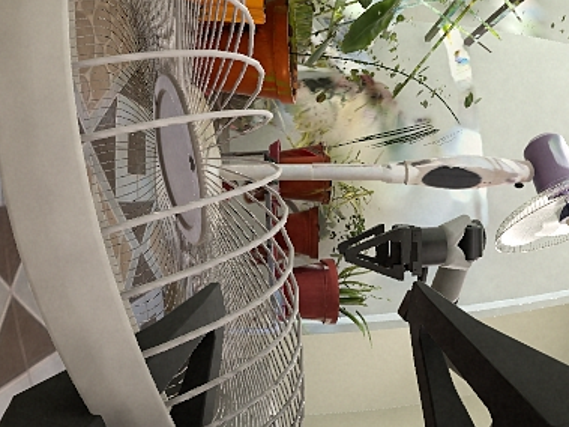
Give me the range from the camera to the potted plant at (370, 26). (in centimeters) The depth is 60.1 cm.
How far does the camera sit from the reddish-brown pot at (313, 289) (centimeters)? Approximately 110.2 cm.
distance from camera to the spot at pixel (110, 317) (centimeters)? About 4.7 cm.
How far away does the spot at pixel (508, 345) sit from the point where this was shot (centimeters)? Approximately 6.4 cm.
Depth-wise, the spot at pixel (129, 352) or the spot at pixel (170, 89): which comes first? Should be the spot at pixel (129, 352).
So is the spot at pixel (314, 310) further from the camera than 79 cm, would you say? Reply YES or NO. YES
